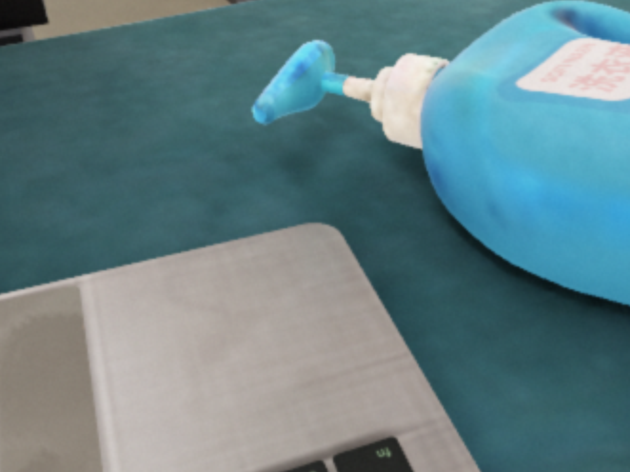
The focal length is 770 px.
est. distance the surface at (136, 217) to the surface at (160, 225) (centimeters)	1.1
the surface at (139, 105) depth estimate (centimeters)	36.5
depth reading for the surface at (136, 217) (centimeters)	29.4
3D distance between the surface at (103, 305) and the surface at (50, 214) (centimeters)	7.6
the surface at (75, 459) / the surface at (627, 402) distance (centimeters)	14.6
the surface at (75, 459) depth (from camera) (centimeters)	19.3
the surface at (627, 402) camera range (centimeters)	21.0
